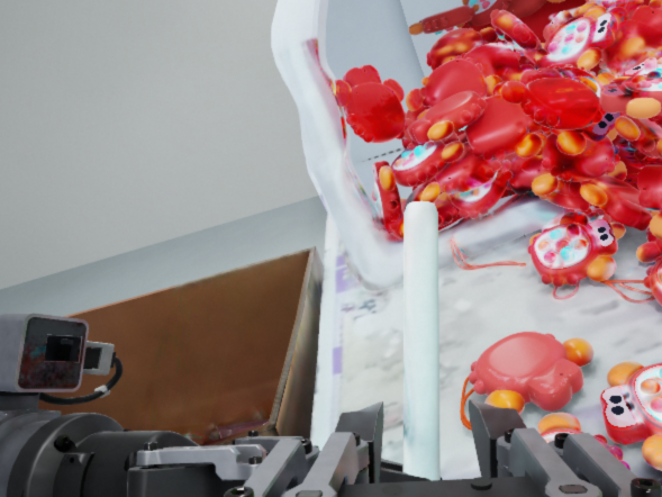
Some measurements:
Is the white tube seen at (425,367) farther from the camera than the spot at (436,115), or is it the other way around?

spot at (436,115)

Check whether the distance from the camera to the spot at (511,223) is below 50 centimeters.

no

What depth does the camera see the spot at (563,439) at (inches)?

5.8

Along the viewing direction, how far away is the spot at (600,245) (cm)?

63.5

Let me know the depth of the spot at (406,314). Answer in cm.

25.4

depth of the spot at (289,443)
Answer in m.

0.146

